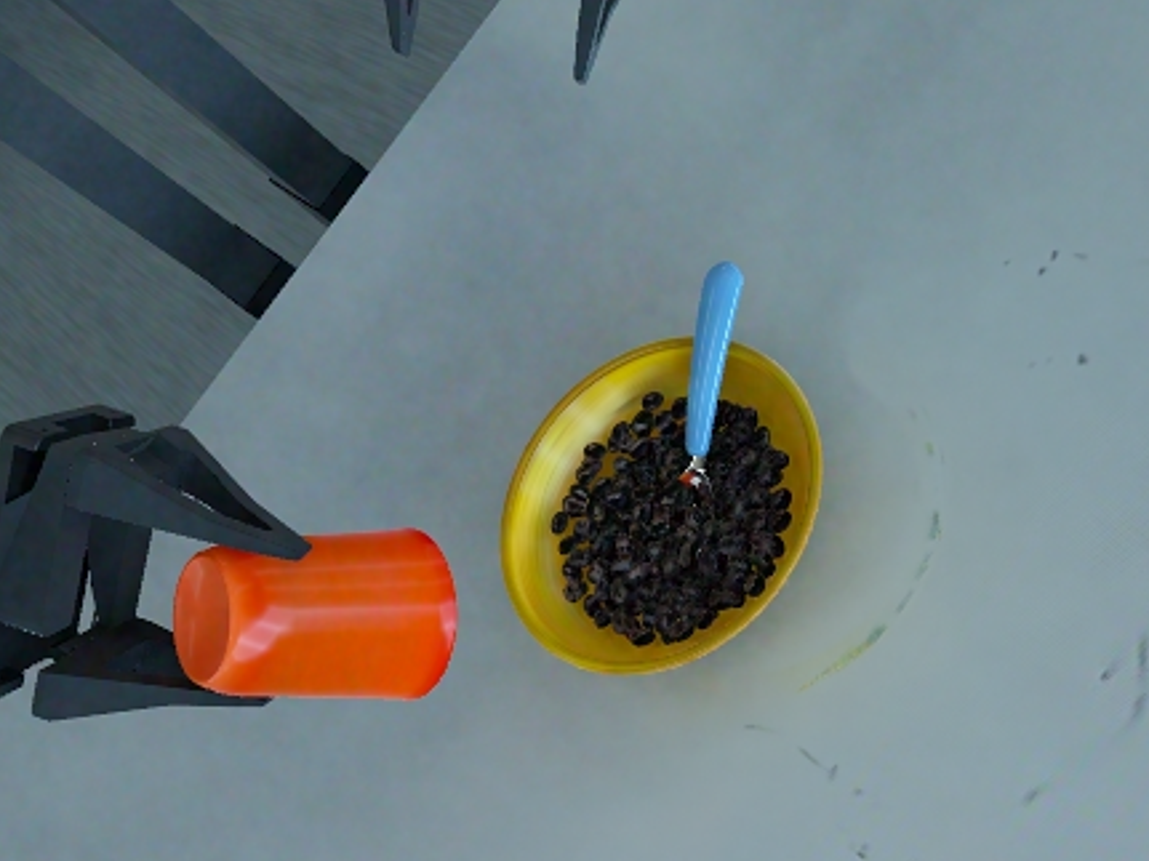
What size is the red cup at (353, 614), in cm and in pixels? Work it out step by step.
Real span ≈ 10.3 cm
Endpoints: (173, 614), (458, 614)
Span in pixels = 458 − 173 = 285 px
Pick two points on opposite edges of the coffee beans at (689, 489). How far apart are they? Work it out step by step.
Real span ≈ 11.1 cm
Endpoints: (623, 633), (730, 401)
Span in pixels = √((730 − 623)² + (633 − 401)²) = 255 px
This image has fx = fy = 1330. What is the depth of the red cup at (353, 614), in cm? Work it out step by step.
Distance = focal length × real span ÷ span in pixels = 1330 × 10.3 ÷ 285 = 48.1 cm
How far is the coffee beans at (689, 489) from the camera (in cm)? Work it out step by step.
Distance = focal length × real span ÷ span in pixels = 1330 × 11.1 ÷ 255 = 57.9 cm
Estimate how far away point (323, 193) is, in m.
1.02
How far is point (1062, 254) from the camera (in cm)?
56.6
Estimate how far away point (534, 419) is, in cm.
67.0
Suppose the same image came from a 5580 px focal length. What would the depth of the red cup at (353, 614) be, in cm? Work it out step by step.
Distance = focal length × real span ÷ span in pixels = 5580 × 10.3 ÷ 285 = 201.7 cm
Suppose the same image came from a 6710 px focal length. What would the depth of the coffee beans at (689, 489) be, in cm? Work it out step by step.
Distance = focal length × real span ÷ span in pixels = 6710 × 11.1 ÷ 255 = 292.1 cm
